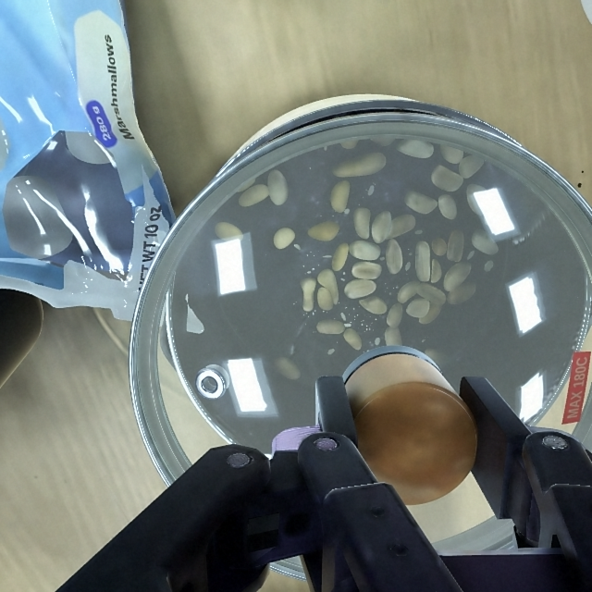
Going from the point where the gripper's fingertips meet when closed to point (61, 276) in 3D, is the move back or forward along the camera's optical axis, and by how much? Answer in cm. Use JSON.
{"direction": "forward", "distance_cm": 6.9}

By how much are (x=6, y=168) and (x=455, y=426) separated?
18.2 cm

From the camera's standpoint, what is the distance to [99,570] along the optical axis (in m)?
0.086

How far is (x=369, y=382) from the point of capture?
0.157 meters

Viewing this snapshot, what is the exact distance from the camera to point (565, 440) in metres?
0.123

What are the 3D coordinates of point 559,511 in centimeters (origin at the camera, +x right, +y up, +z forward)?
(4.3, -3.5, 9.6)

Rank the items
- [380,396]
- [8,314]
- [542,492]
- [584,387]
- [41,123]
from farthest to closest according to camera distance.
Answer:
[8,314] → [41,123] → [584,387] → [380,396] → [542,492]

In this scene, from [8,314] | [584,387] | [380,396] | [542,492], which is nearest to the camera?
[542,492]

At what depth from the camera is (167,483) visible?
204 millimetres

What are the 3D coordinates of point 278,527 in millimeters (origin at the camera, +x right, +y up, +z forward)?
(-3, -46, 116)

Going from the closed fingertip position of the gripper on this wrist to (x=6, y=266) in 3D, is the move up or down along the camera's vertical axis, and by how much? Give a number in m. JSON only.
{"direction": "up", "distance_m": 0.043}

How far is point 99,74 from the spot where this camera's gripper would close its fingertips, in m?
0.165

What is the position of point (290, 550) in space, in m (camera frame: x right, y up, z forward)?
(-0.001, -0.051, 0.118)

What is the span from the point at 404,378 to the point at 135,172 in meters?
0.139

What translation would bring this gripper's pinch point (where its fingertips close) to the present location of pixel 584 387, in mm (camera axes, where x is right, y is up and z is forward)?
(65, 2, 23)

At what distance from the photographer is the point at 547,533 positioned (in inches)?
4.01

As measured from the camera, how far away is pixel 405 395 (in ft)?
0.484

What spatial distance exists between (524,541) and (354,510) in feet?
0.182

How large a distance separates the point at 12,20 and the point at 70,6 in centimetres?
2.1

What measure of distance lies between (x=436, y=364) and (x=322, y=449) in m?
0.070

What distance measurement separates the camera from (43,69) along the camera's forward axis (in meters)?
0.209

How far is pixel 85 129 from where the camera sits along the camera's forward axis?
21.4cm

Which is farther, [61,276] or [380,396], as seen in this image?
[61,276]

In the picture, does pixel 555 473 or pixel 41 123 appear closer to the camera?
pixel 555 473

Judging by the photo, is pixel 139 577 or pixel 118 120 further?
pixel 118 120

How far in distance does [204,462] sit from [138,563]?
0.094 ft

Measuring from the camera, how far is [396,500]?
9.5 centimetres
